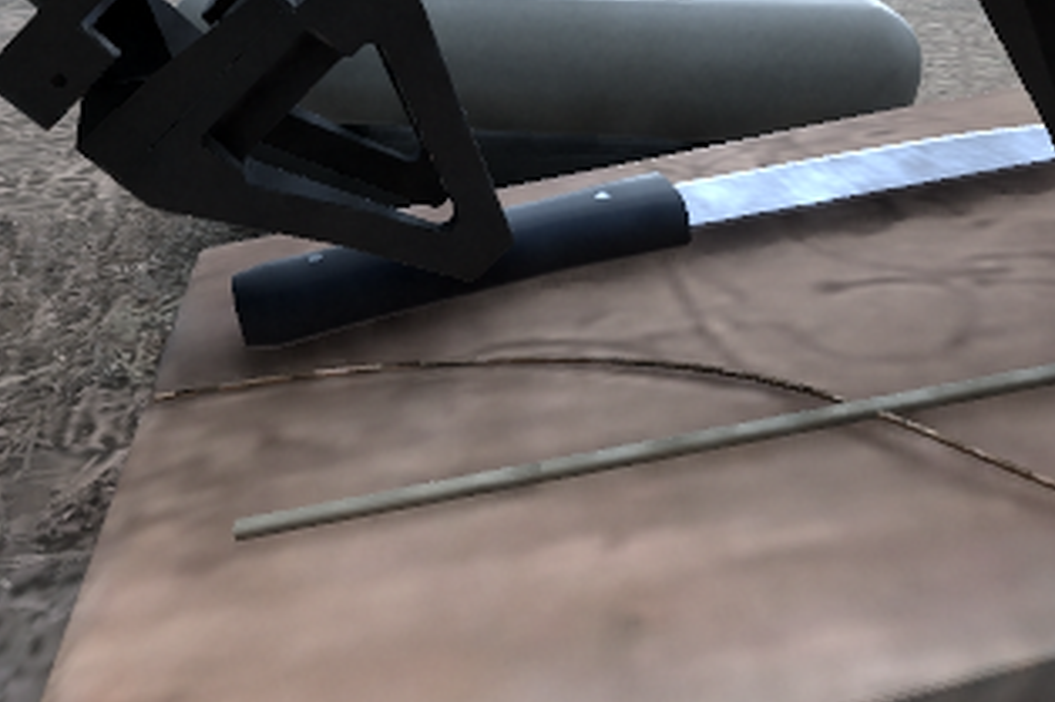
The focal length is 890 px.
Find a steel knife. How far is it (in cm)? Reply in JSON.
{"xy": [576, 240], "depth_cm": 21.9}
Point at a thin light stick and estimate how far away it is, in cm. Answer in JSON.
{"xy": [596, 458], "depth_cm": 15.7}
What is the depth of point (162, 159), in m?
0.159
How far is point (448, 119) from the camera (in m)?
0.181
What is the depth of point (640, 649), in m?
0.124
